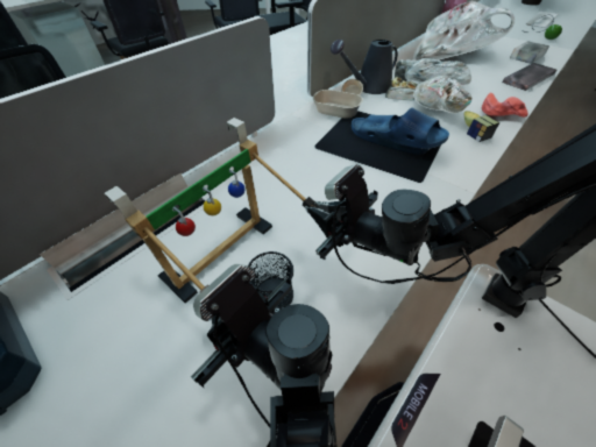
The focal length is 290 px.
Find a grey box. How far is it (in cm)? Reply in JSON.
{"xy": [526, 56], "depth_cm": 138.8}
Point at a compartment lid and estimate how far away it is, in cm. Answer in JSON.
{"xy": [101, 233], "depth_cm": 73.0}
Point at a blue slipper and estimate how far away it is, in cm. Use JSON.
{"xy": [419, 127], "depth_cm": 87.2}
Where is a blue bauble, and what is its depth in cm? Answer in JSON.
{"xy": [238, 187], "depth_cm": 56.5}
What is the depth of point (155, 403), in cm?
50.1
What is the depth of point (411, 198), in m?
0.387
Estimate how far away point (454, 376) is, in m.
0.515
